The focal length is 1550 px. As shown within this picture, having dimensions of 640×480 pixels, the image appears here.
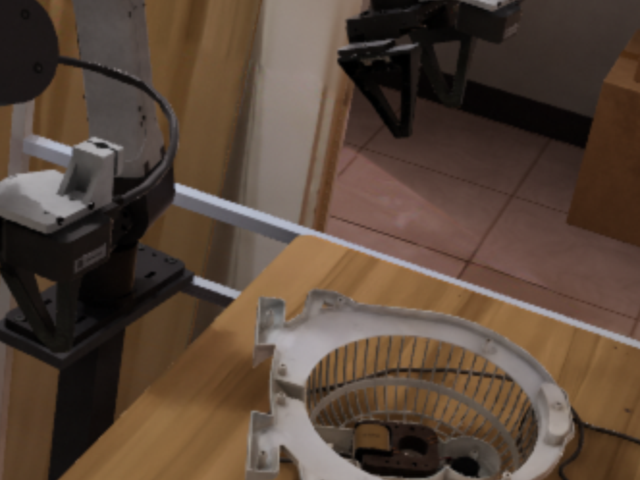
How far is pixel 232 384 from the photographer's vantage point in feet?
4.650

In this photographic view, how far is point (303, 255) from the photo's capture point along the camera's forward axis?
1643 millimetres

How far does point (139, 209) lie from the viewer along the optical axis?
1.403 m

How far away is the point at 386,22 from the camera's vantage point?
4.023 ft

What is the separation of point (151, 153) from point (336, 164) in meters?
0.998

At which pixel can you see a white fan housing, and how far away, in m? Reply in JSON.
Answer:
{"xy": [293, 436], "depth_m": 1.228}

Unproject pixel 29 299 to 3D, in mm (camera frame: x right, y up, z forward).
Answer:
(-166, -34, 902)

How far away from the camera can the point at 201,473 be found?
1300mm

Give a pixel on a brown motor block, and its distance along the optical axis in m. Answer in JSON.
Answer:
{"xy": [392, 438], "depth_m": 1.321}

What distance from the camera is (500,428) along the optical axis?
1.354m

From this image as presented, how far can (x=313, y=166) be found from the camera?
2377mm

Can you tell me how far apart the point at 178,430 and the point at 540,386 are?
0.313 metres

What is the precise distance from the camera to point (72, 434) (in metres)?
1.553

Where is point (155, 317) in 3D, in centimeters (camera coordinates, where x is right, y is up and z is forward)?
(-26.1, -12.2, 248.5)
